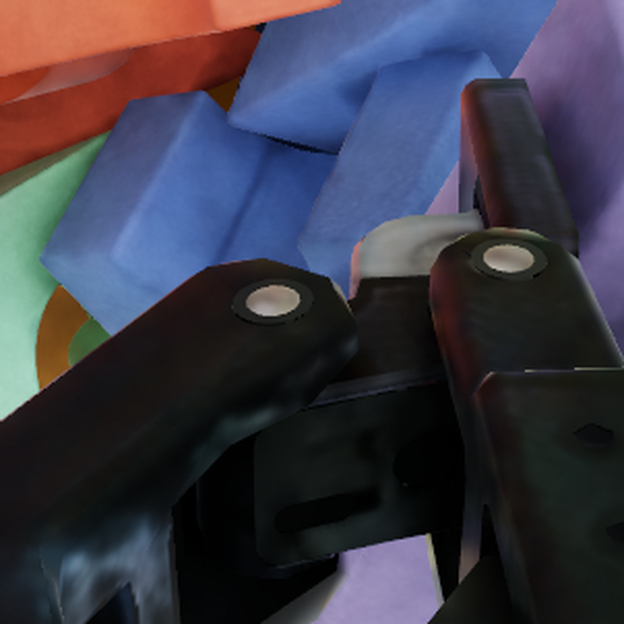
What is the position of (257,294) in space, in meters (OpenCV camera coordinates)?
(-0.004, -0.001, 0.115)

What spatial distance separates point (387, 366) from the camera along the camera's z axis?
0.117 meters

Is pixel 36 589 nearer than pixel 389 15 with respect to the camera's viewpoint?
Yes

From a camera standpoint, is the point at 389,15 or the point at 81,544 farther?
the point at 389,15

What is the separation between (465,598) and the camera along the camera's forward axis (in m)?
0.091

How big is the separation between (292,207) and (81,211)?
0.035 meters

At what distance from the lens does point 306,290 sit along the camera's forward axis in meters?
0.116

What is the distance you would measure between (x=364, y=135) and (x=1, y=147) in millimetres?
81

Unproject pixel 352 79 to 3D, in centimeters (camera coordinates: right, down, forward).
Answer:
(0.6, -3.7, 24.8)

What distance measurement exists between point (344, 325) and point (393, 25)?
0.126 metres

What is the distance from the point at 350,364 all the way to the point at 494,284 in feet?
0.041

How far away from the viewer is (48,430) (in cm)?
10.1

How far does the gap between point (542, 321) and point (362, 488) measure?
0.76 inches

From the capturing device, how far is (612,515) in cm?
8.6

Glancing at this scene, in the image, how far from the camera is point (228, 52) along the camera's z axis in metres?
0.283

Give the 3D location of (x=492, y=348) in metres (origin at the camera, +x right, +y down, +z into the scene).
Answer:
(0.013, 0.003, 0.109)

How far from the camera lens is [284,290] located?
0.115m

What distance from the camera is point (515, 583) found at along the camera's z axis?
8.7 cm

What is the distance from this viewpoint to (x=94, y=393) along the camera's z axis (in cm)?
10.4

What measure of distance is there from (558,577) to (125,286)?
0.181 meters
